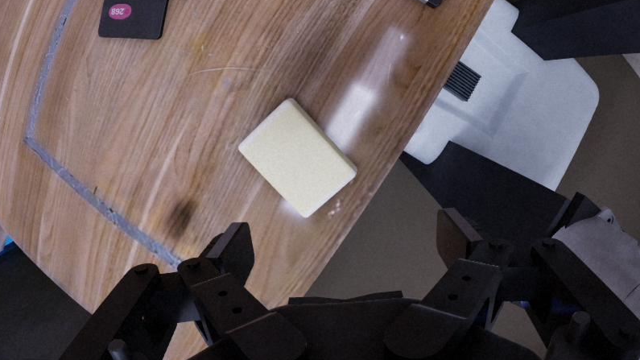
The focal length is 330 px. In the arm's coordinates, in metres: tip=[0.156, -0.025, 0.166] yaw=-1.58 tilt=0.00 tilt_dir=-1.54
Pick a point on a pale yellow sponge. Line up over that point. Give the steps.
Pale yellow sponge: at (306, 181)
Where the gripper would land: (340, 156)
Offset right in the picture ≈ -0.036 m
Offset up in the picture ≈ -0.023 m
Picture right, in the arm's axes = (cos(yaw), sin(yaw)) = (cos(-1.58), sin(-1.58)) = (-0.009, -1.000)
Picture up, in the arm's axes = (-sin(yaw), cos(yaw)) = (1.000, -0.009)
Move = offset right × picture right + offset up × picture up = -0.036 × (-0.009, -1.000) + (-0.023) × (1.000, -0.009) = (-0.023, 0.036) m
New position = tip + move = (0.156, -0.025) + (-0.023, 0.036) = (0.133, 0.011) m
Distance to move = √((-0.023)² + 0.036²) = 0.043 m
Lined up to begin with (within 0.02 m)? 0.043 ≥ 0.02, so no
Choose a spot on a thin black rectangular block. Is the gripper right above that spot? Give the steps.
Thin black rectangular block: at (138, 11)
Where the gripper would land: (340, 156)
Offset right in the picture ≈ -0.216 m
Offset up in the picture ≈ 0.180 m
Picture right, in the arm's axes = (cos(yaw), sin(yaw)) = (cos(-1.58), sin(-1.58)) = (-0.009, -1.000)
Picture up, in the arm's axes = (-sin(yaw), cos(yaw)) = (1.000, -0.009)
Move = offset right × picture right + offset up × picture up = -0.216 × (-0.009, -1.000) + 0.180 × (1.000, -0.009) = (0.182, 0.214) m
New position = tip + move = (0.156, -0.025) + (0.182, 0.214) = (0.338, 0.189) m
Distance to move = √(0.182² + 0.214²) = 0.281 m
Lined up (within 0.02 m)? 0.281 ≥ 0.02, so no
